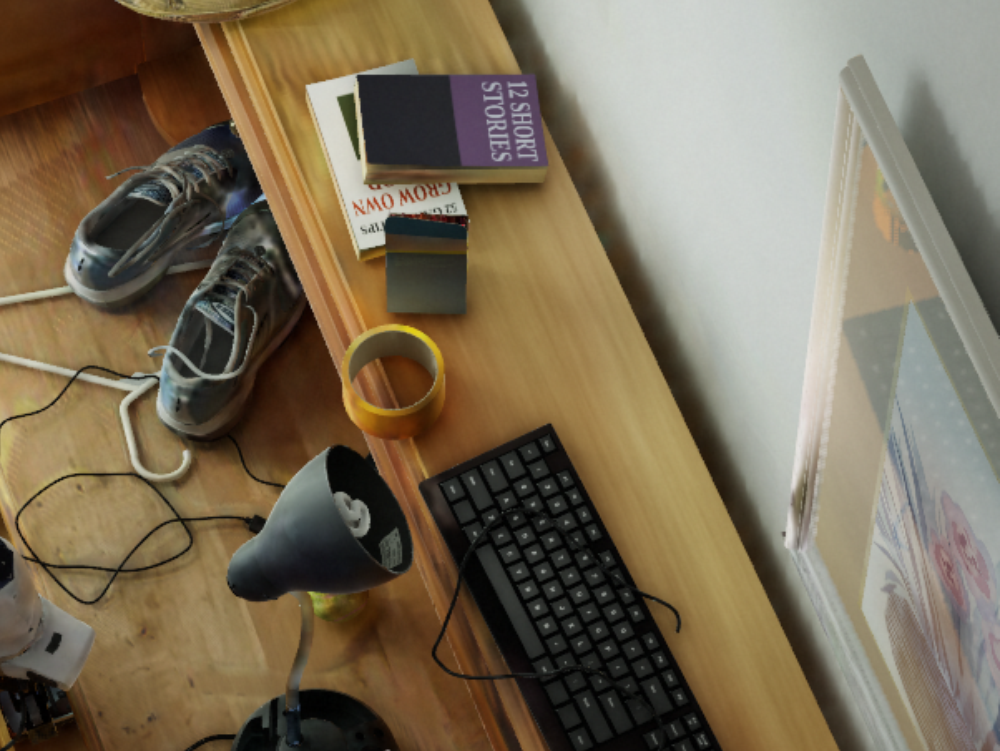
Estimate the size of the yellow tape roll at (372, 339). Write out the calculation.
Physical span: about 10.2 cm
Opposite edges: (393, 323), (393, 439)
Span in the image = 439 - 323 = 116 px
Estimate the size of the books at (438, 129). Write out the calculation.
Physical span: about 17.1 cm
Opposite edges: (357, 129), (543, 129)
Span in the image = 543 - 357 = 186 px
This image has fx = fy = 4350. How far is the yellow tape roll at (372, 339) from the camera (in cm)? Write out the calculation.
Distance from the camera = focal length * physical span / span in the image = 4350 * 10.2 / 116 = 382.5 cm
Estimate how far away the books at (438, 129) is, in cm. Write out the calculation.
Distance from the camera = focal length * physical span / span in the image = 4350 * 17.1 / 186 = 399.9 cm
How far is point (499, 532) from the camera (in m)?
3.787
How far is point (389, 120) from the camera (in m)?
3.952
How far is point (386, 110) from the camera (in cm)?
395.8
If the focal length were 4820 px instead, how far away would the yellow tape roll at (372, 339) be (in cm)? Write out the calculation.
Distance from the camera = focal length * physical span / span in the image = 4820 * 10.2 / 116 = 423.8 cm
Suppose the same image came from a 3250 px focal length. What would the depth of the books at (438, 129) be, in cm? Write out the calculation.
Distance from the camera = focal length * physical span / span in the image = 3250 * 17.1 / 186 = 298.8 cm
